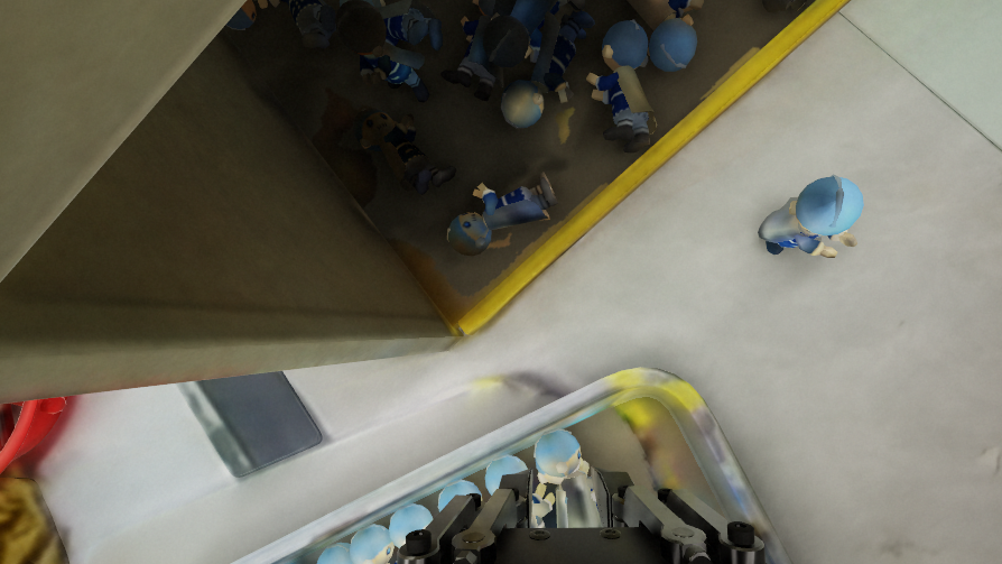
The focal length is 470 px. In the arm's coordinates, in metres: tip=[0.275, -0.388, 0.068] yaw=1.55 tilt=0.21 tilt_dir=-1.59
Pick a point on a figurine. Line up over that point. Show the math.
Figurine: pixel (317, 33)
Going straight down, the gripper lands at: (564, 467)
Offset right in the image ~ -0.149 m
Offset up in the image ~ 0.256 m
Image right, in the arm's axes = (cos(yaw), sin(yaw)) = (cos(1.55), sin(1.55)) = (0.021, 1.000)
Image up, in the arm's axes = (-sin(yaw), cos(yaw)) = (-1.000, 0.021)
Move = offset right * image right + offset up * image up = -0.149 * (0.021, 1.000) + 0.256 * (-1.000, 0.021) = (-0.259, -0.144) m
Target = tip + move = (0.275, -0.388) + (-0.259, -0.144) = (0.016, -0.532) m
Distance to move = sqrt((-0.259)**2 + (-0.144)**2) = 0.296 m
Lined up already (within 0.02 m)? 0.296 >= 0.02, so no
